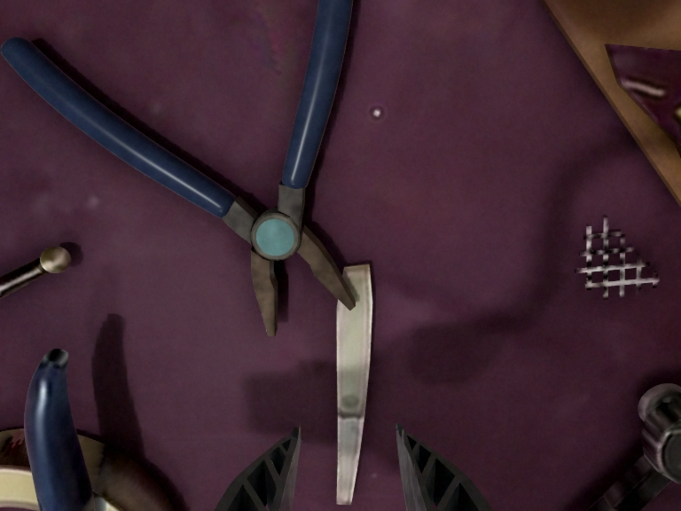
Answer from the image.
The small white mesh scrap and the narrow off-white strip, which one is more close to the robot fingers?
Between the narrow off-white strip and the small white mesh scrap, the end-of-arm tool is nearest to the narrow off-white strip.

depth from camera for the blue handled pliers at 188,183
Looking through the camera, the blue handled pliers are about 16.0 cm away.

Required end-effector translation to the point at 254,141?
From the current fingertip position, the point at 254,141 is reached by moving 3.2 cm to the left, 9.4 cm up and 2.1 cm forward.

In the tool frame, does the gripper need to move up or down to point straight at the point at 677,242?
To aim directly at the point at 677,242, the end effector must shift, in its own frame, up.

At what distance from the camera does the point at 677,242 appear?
The point at 677,242 lies at roughly 18.0 cm from the camera.

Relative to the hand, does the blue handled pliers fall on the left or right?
The side of the gripper that the blue handled pliers is on is the left.

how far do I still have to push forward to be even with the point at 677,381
The axial distance from the jaws to the point at 677,381 is 2.0 cm.

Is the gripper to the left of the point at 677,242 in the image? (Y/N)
Y

